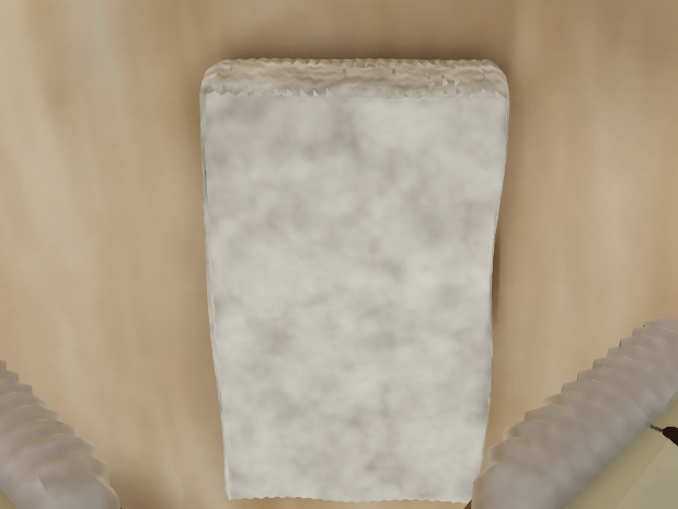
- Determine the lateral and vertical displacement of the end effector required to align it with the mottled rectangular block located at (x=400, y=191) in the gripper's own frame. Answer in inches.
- right 0.7 in, up 1.1 in
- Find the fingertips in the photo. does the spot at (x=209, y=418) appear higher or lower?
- lower
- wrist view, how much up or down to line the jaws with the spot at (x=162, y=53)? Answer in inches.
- up 2.0 in
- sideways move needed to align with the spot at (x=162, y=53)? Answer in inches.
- left 1.4 in
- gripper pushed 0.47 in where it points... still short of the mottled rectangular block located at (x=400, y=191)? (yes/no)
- yes
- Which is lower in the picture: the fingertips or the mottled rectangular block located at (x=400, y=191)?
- the fingertips
